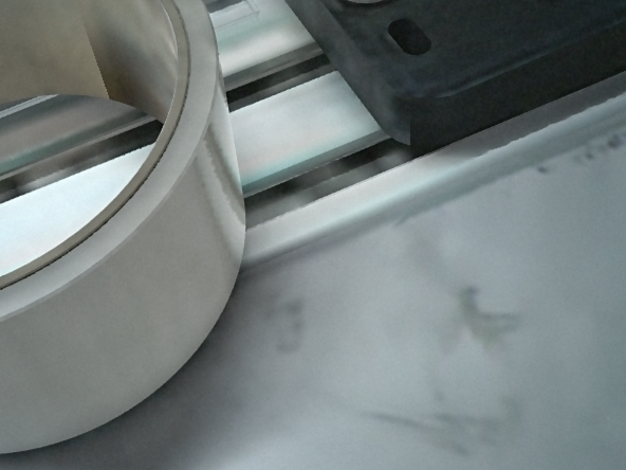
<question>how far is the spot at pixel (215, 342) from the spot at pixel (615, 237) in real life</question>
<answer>0.076 m</answer>
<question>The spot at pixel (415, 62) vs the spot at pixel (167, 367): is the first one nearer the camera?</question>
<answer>No</answer>
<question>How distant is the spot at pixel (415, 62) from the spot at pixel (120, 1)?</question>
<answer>0.058 m</answer>
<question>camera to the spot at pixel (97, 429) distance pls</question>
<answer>0.133 m</answer>
